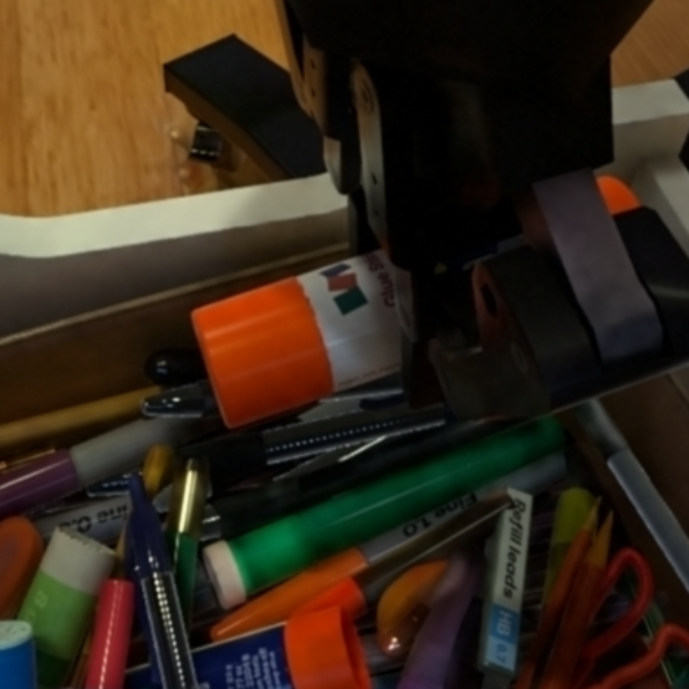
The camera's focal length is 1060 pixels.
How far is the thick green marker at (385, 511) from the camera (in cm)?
34.8
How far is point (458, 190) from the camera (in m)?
0.161
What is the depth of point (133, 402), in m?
0.332
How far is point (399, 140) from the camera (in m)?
0.165
